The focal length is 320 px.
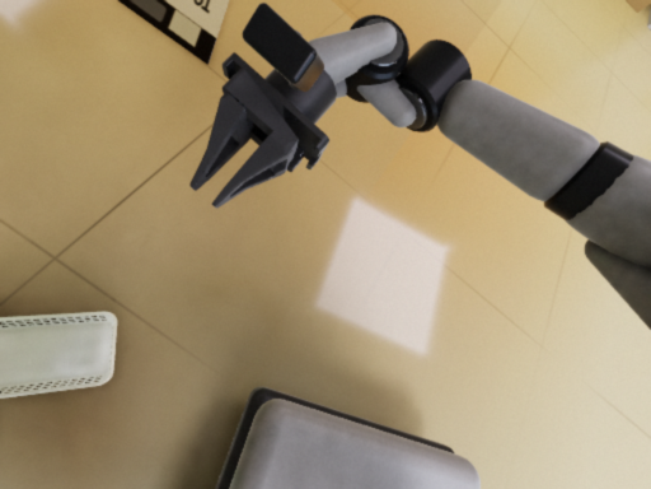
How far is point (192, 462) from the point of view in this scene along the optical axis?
0.624m

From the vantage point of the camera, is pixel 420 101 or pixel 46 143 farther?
pixel 46 143

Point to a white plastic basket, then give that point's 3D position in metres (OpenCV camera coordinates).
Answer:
[57, 353], at (-0.497, 0.202, 0.595)

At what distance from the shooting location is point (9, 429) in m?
0.545

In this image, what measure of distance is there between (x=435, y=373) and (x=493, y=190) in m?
0.703

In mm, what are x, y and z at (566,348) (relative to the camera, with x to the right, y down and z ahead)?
(813, 350, 1081)

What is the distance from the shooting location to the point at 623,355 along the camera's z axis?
1176mm

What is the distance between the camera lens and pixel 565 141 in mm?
247

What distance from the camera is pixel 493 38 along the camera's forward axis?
4.823ft

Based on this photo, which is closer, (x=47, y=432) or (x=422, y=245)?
(x=47, y=432)

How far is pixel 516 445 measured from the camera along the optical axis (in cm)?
90.3

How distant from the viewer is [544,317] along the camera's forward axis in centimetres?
108.4

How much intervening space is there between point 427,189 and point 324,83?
2.802 ft

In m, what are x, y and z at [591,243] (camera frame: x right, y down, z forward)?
(0.224, -0.001, 0.269)

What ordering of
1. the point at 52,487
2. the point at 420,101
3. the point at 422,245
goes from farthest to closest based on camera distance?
the point at 422,245, the point at 52,487, the point at 420,101

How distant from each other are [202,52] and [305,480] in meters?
1.023

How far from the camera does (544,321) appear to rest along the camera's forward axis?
1079 mm

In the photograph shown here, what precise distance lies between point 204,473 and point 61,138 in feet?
2.502
